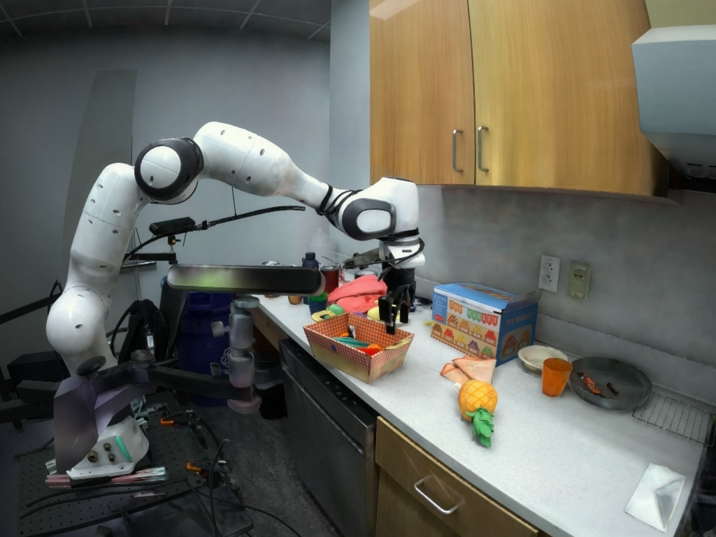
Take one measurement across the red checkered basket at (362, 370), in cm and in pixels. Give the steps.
Actual size ≈ 28.8 cm
Opposite edges: (304, 330), (402, 362)
Size in the image = √((402 - 304)² + (362 - 330)²) = 103 px
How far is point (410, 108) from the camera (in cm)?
96.5
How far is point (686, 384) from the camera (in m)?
0.62
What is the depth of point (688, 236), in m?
0.62
